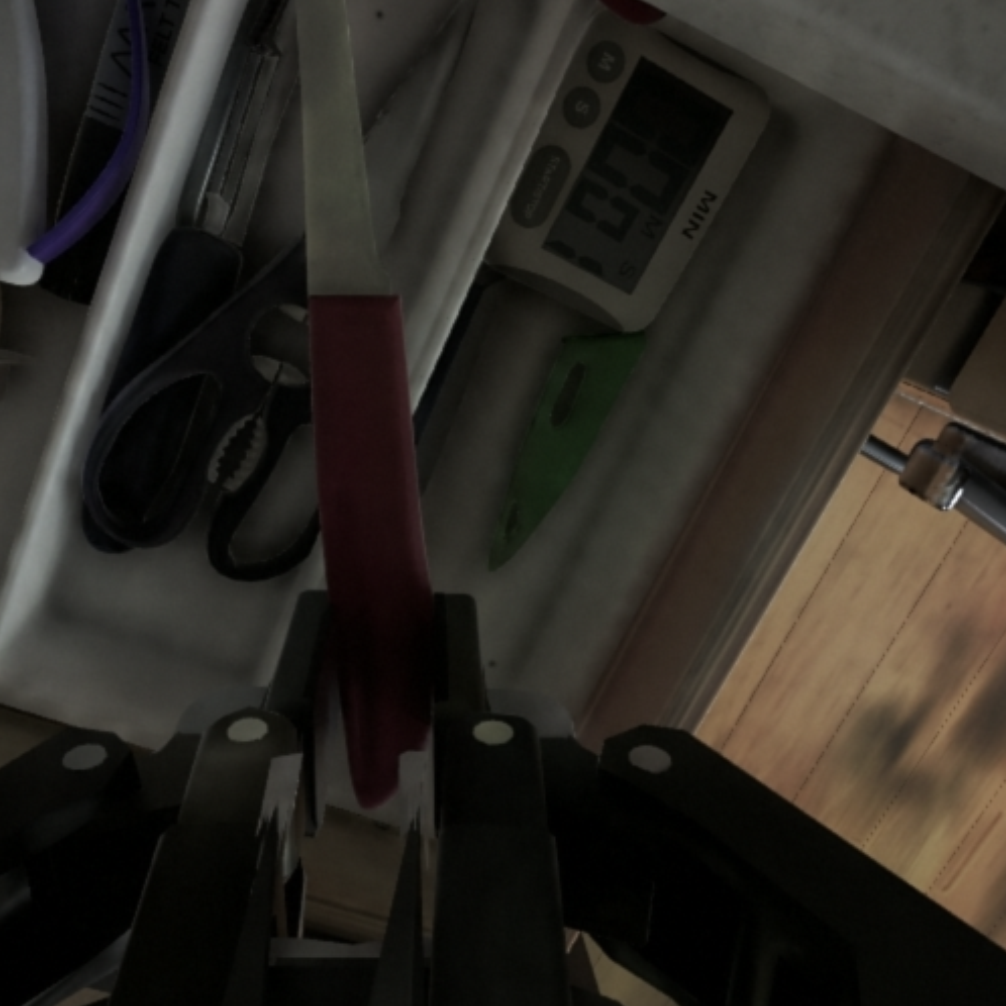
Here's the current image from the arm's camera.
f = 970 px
Give me a length estimate for the green knife cover.
Answer:
Maybe 3.6 inches.
Please check if the green knife cover's width goes beyond 0.41 inches. Reply YES or NO.
Answer:
YES
Now determine: the red handled knife at pixel x=368, y=386 or the black handled scissors at pixel x=283, y=277, which is farther from the camera?
Answer:
The black handled scissors is further.
